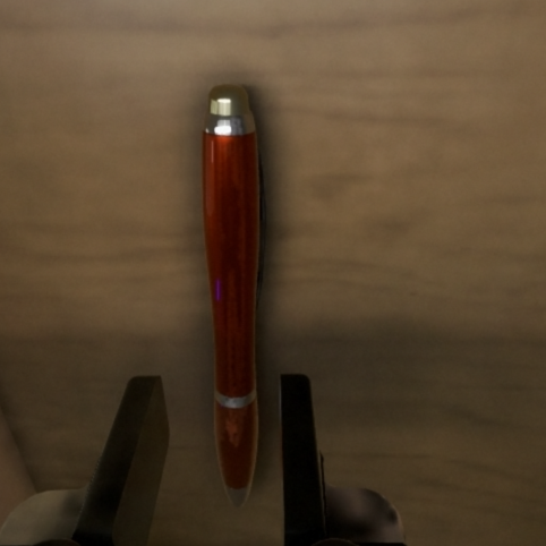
depth excess of the spot at pixel (43, 305) over the red pen at (223, 196): 3 centimeters
depth excess of the spot at pixel (518, 259) over the spot at pixel (385, 513): 5 centimeters
depth excess of the spot at pixel (450, 445) over the spot at pixel (539, 250): 4 centimeters
farther item, the spot at pixel (474, 494) vs the spot at pixel (163, 280): the spot at pixel (474, 494)
the spot at pixel (385, 513)–the red pen at (223, 196) distance: 7 centimeters
real distance the spot at pixel (539, 250) to the spot at pixel (474, 494): 10 centimeters
direct distance the spot at pixel (163, 280)–the spot at pixel (43, 305): 4 centimeters
